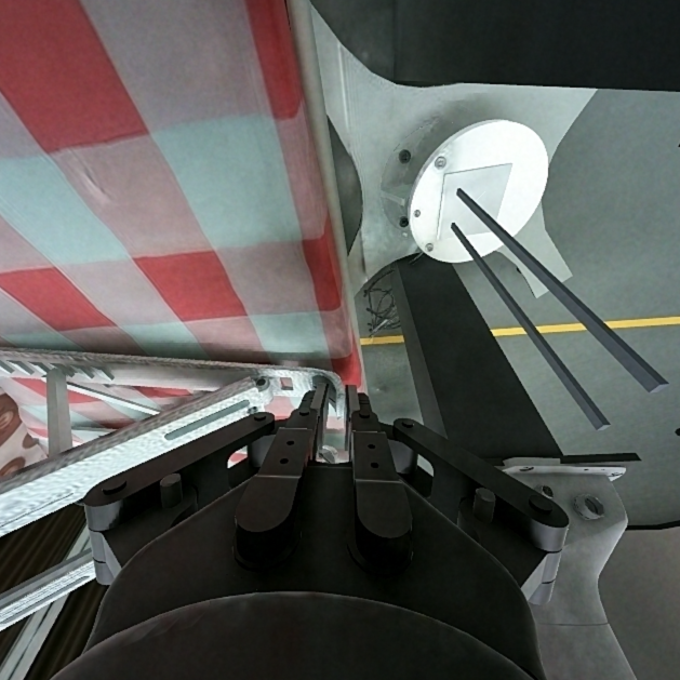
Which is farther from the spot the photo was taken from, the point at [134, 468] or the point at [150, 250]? Between the point at [134, 468] and the point at [150, 250], the one lying at greater depth is the point at [150, 250].
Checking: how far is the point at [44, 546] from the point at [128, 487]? The estimated distance from the point at [128, 487] to the point at [44, 546] is 85.9 centimeters.
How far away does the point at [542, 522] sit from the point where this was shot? Seen from the camera, the point at [542, 522] lies at a depth of 6.3 centimeters.
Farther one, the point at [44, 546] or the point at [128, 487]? Measured from the camera, the farther of the point at [44, 546] and the point at [128, 487] is the point at [44, 546].
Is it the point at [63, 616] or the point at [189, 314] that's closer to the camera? In this photo, of the point at [63, 616] and the point at [189, 314], the one closer to the camera is the point at [189, 314].
